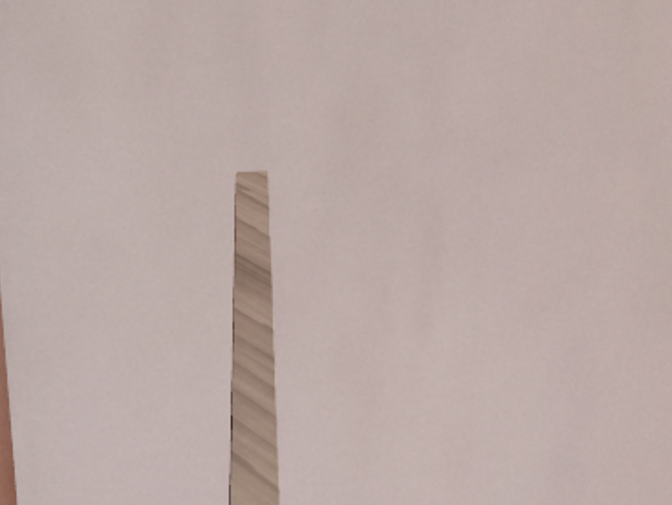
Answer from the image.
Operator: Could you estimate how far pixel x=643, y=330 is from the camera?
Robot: 49.1 cm
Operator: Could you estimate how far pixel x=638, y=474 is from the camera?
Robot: 51.4 cm
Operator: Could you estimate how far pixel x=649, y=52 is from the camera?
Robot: 45.2 cm
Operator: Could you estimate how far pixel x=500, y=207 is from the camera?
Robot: 47.0 cm
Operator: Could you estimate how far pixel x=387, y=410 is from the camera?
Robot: 49.8 cm
